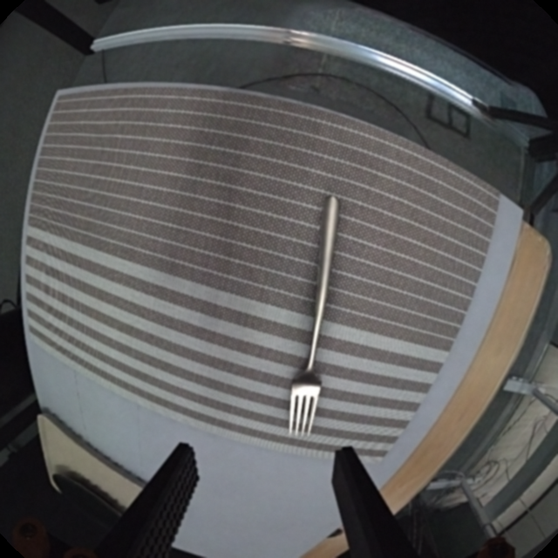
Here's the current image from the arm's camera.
Tell me how far it is between the silver metal fork near (302,384) and point (487,227). [cm] Number only.
20.4
Camera-wise, point (302,384) or point (265,64), which is closer?
point (302,384)
Find the distance between the silver metal fork near (302,384) and the camera. [cm] Number only.
19.8
in the picture how much farther away point (154,398) is than point (244,255)
[cm] Number only.
3.3
Report the point-to-point distance between point (302,384) and point (244,255). [cm] Number only.
11.1
depth of point (343,156)
[cm] Number only.
16.4
Less than 9 centimetres between the lens and point (487,227)? Write 1 for yes and 0 for no.
0
Not the pixel distance, the real one: how far is point (154,398) from point (265,64)? [cm] Number only.
95.3
